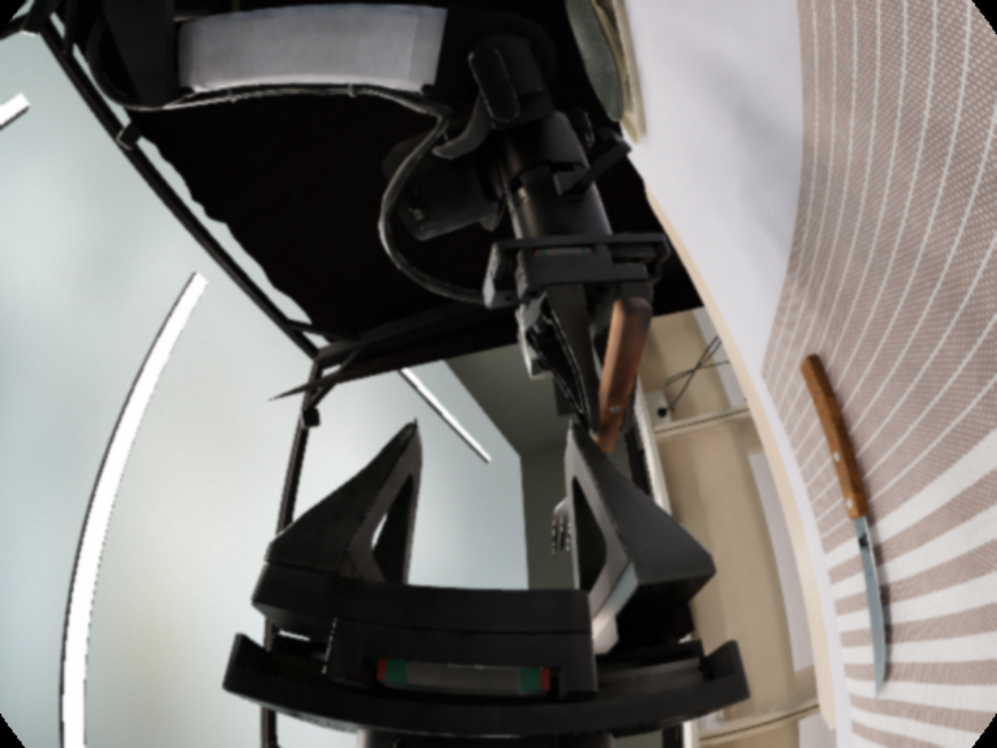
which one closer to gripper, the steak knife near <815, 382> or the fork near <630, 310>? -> The fork
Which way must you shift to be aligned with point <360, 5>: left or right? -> Left
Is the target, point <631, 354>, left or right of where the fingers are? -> Right
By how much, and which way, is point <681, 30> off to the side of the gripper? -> Right: 136 mm
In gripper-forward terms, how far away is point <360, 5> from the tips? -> 160 mm
